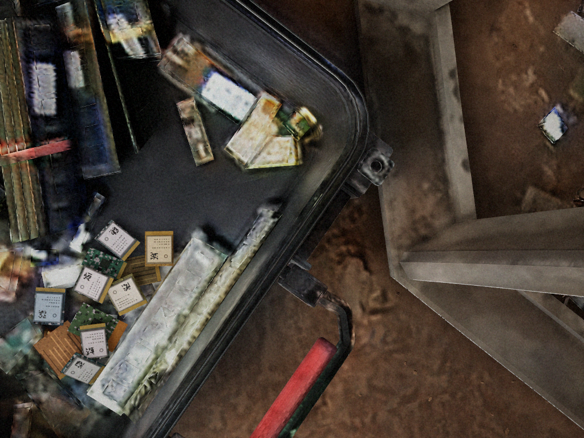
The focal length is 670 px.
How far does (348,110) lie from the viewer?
15.22 inches

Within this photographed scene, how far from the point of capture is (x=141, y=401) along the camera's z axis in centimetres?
42.8

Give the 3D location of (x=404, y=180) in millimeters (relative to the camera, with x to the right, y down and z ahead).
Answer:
(77, -27, 461)

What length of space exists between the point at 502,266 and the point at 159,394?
222mm

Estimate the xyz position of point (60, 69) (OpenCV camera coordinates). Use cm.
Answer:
(-15.0, -9.7, 43.2)

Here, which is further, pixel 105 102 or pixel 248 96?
pixel 248 96

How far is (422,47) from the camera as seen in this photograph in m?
0.46

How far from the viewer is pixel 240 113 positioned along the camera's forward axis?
1.535 feet

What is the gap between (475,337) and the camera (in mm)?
464

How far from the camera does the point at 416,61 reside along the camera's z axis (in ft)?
1.50

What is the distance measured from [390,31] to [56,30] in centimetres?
22.2

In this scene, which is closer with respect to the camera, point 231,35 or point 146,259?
point 231,35

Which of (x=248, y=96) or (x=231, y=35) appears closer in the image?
(x=231, y=35)

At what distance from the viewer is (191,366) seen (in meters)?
0.37

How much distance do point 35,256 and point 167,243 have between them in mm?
86

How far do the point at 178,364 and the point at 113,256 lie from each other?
0.09 metres

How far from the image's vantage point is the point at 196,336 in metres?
0.43
